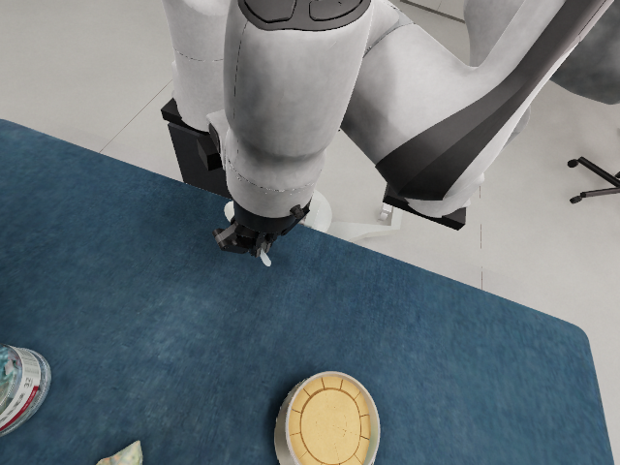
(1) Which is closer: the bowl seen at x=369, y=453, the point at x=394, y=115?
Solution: That's the point at x=394, y=115.
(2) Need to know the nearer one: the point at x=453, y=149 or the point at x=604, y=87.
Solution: The point at x=453, y=149 is the nearer one.
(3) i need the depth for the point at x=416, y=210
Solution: 0.610 m or so.
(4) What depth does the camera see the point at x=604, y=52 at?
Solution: 0.321 m or so.
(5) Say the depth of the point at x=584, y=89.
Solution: Close to 0.358 m.
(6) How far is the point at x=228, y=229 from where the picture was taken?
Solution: Roughly 0.350 m.
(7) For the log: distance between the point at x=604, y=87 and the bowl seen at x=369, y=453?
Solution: Close to 0.508 m.
